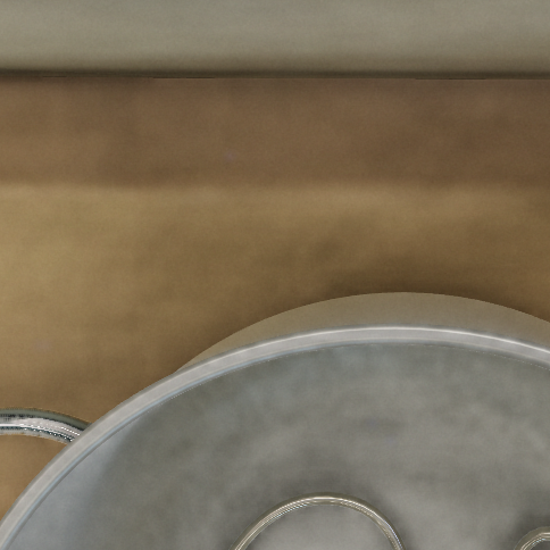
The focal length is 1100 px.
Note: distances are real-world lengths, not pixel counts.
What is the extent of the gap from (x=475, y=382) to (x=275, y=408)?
0.114 ft

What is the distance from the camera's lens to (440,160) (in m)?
0.18

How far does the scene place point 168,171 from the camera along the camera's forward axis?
190mm

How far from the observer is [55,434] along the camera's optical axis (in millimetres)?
141

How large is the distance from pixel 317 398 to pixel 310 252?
0.99 inches

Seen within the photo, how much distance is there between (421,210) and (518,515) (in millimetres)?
56

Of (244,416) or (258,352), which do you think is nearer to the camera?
(258,352)

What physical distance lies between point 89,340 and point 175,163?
3.5 cm

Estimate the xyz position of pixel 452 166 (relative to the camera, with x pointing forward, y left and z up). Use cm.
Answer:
(18.3, -3.0, 1.8)

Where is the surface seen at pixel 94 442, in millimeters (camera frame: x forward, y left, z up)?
(132, 21, -20)

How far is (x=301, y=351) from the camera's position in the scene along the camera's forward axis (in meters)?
0.13

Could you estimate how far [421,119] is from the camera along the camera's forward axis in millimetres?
183

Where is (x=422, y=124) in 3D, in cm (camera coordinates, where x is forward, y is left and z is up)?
(18.3, -2.5, 2.5)

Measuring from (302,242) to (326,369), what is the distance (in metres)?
0.02

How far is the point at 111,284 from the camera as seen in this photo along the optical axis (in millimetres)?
194

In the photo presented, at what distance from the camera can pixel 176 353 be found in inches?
7.66

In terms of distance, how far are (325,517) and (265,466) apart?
0.046 feet

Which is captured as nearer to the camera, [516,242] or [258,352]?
[258,352]

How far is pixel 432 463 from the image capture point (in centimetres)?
19.0

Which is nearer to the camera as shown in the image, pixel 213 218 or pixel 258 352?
pixel 258 352

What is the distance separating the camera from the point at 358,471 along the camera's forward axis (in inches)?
7.56
